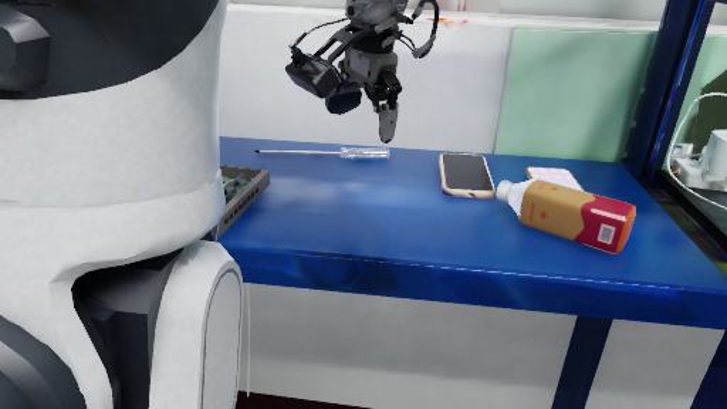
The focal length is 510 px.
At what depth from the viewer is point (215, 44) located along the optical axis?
0.374 metres

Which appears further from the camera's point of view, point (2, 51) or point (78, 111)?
point (78, 111)

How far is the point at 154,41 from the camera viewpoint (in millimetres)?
319

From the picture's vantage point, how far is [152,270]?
1.226ft

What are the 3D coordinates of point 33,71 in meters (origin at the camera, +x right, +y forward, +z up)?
(-0.187, 0.289, 0.075)

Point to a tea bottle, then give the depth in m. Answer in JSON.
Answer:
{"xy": [571, 219], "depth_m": 0.671}

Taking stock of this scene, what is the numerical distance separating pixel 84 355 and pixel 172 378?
75mm

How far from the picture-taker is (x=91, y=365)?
0.324 metres

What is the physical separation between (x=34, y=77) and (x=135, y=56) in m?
0.056

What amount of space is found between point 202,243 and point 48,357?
149mm

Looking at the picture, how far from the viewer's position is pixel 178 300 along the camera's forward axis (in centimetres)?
38.1

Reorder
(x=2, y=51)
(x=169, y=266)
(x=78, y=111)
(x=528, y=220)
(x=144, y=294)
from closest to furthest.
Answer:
1. (x=2, y=51)
2. (x=78, y=111)
3. (x=144, y=294)
4. (x=169, y=266)
5. (x=528, y=220)

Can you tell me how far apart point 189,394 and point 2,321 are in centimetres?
14.1

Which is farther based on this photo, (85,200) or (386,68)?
(386,68)

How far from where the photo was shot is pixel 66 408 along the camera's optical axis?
30.4 cm

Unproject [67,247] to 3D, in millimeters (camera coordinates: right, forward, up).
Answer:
(-180, 310, -26)

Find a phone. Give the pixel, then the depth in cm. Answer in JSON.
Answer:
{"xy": [467, 183], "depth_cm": 81.2}

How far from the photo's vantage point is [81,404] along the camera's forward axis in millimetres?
316

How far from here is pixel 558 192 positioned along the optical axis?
687 millimetres
